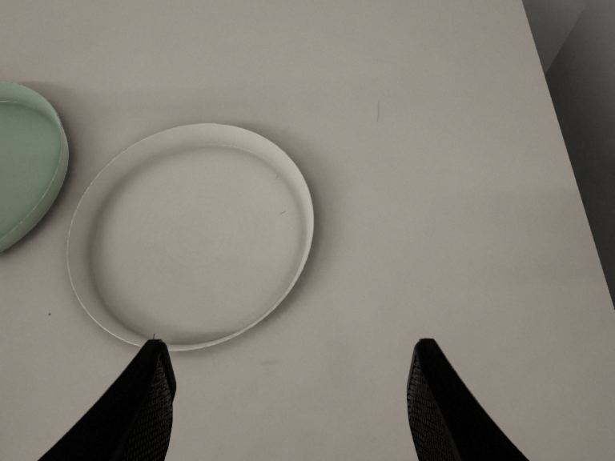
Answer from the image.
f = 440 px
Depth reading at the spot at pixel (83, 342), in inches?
about 12.3 inches
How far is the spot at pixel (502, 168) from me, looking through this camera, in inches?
about 13.8 inches
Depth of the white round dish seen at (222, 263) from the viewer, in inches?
about 12.9 inches
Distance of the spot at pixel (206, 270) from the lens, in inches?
about 12.9 inches
